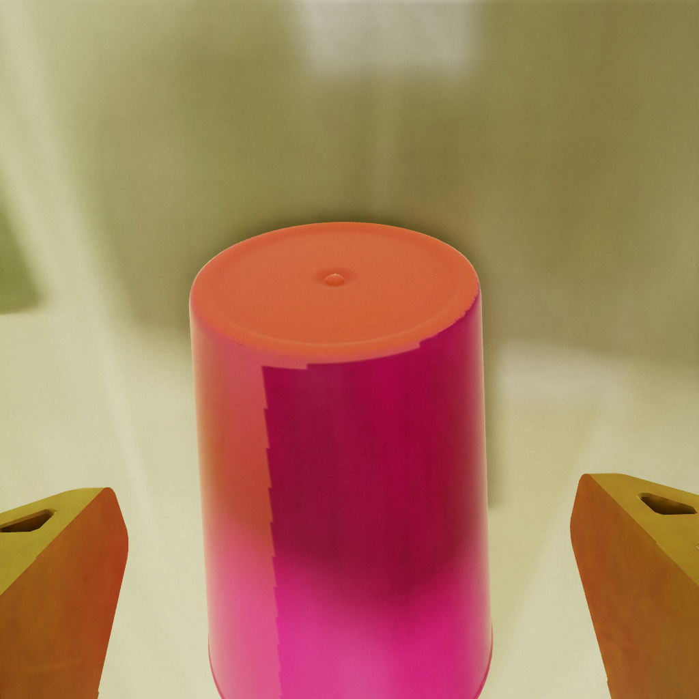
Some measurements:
1. I want the one farther from the camera, pixel (x=341, y=695) or pixel (x=437, y=345).
A) pixel (x=437, y=345) B) pixel (x=341, y=695)
B
2. Work out how far pixel (x=637, y=614) is from pixel (x=386, y=678).
A) 1.1 inches B) 1.7 inches
B
3. Pixel (x=637, y=614) further away than pixel (x=481, y=481)?
A) No B) Yes
A
4. Calculate the distance from pixel (x=461, y=428) to pixel (x=481, y=481). (Unit: inches)
0.7 inches
